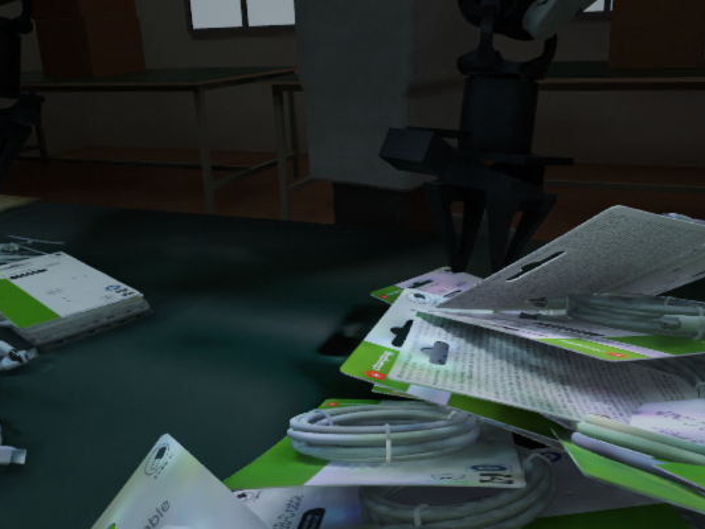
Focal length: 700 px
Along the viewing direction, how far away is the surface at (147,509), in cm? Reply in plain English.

From the viewpoint of this photo, the surface at (147,509) is 24.0 cm away.

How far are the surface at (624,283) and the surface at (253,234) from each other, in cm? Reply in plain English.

The segment joining the surface at (624,283) and the surface at (253,234) has a length of 56.0 cm.

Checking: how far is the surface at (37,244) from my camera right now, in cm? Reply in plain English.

The surface at (37,244) lies at roughly 85.2 cm from the camera.

